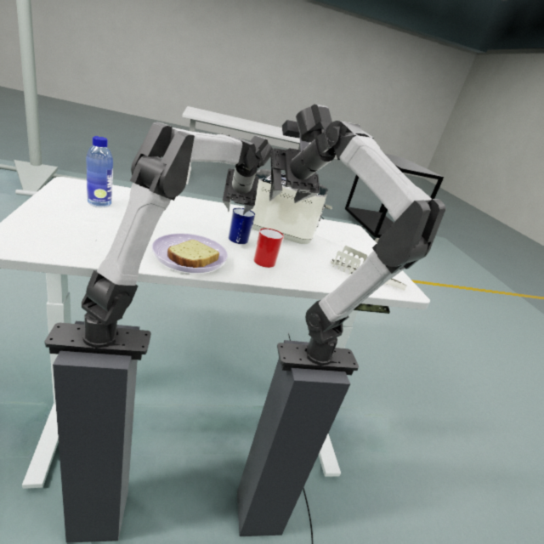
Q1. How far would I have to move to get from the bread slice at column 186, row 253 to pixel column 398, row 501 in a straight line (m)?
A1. 1.227

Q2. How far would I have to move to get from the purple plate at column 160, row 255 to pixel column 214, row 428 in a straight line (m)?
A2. 0.849

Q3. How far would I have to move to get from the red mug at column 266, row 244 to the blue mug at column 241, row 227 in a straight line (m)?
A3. 0.115

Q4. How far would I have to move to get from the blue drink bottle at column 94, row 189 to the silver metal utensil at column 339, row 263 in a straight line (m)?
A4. 0.784

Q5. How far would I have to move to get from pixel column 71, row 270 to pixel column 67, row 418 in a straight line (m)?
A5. 0.326

